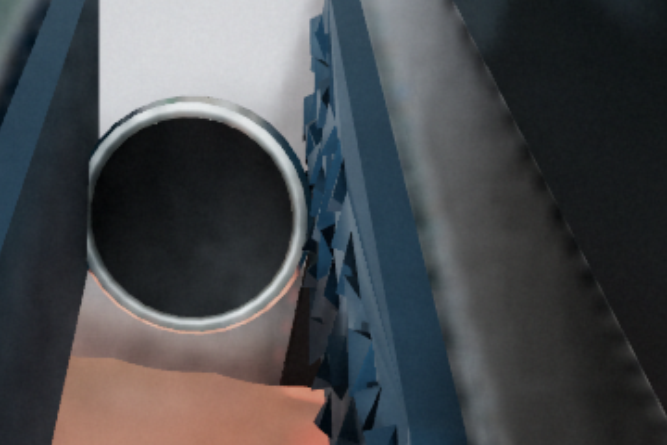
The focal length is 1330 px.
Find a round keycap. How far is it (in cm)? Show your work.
Pixel: (225, 223)
Opposite edges: (200, 96), (200, 333)
Size in pixels = 333 - 96 = 237 px
Real size: about 1.6 cm
Depth = focal length * real size / size in pixels = 1330 * 1.6 / 237 = 9.0 cm
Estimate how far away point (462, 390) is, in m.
0.048
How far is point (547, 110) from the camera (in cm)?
16.5
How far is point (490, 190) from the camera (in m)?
0.061
